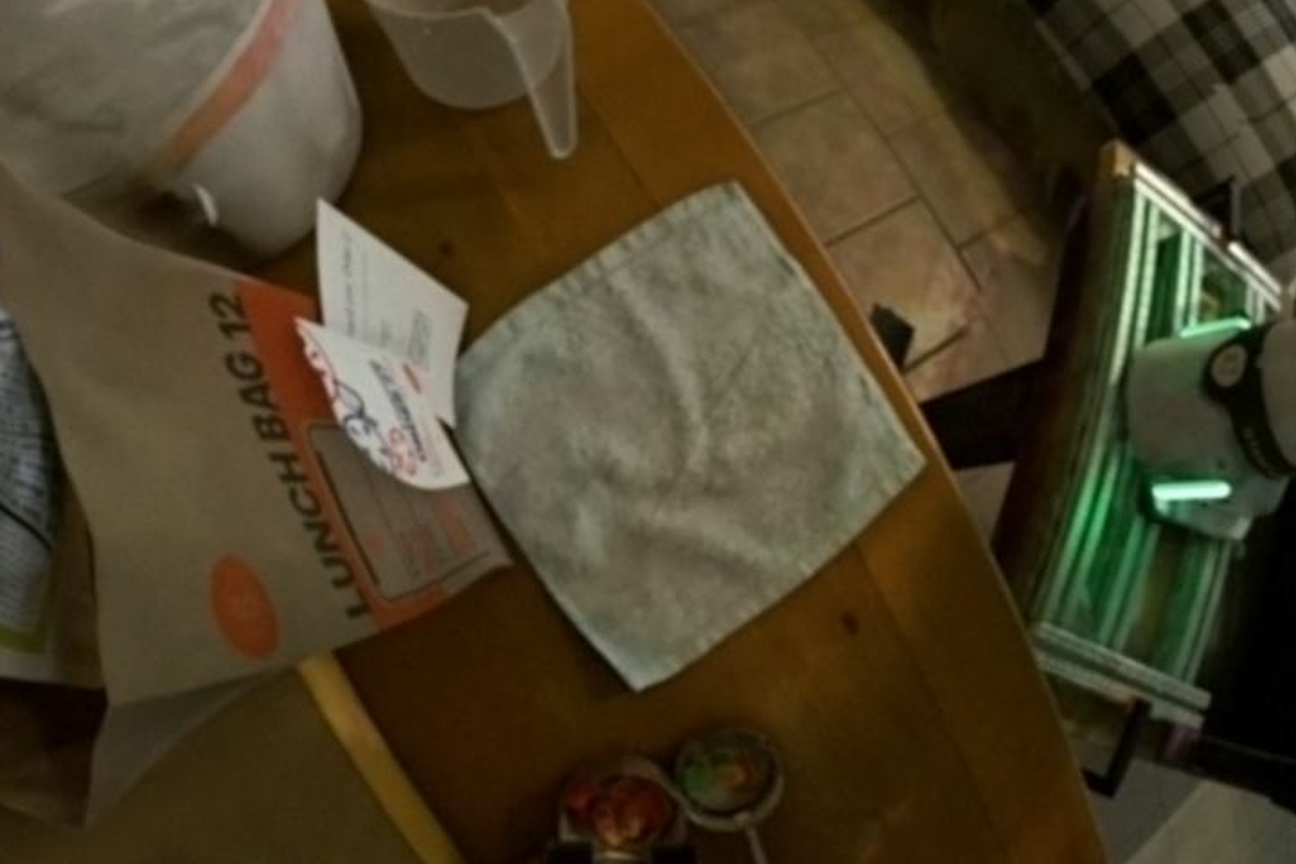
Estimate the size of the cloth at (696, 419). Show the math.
Real span ≈ 23.2 cm
Edge pixels: (517, 543), (837, 322)
Span in the image = sqrt((837 - 517)^2 + (543 - 322)^2) = 389 px
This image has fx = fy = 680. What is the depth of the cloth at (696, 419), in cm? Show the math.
Distance = focal length * real span / span in the image = 680 * 23.2 / 389 = 40.6 cm
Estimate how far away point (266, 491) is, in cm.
18.3
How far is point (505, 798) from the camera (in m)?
0.35
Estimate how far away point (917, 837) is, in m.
0.36
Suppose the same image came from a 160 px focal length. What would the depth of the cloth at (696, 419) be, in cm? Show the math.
Distance = focal length * real span / span in the image = 160 * 23.2 / 389 = 9.5 cm
